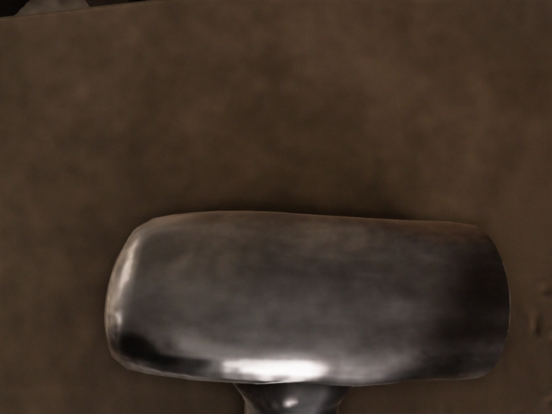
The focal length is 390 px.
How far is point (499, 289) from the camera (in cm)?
7.2
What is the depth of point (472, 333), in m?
0.07
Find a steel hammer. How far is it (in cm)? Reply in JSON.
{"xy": [272, 306], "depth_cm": 6.9}
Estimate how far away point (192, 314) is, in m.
0.07
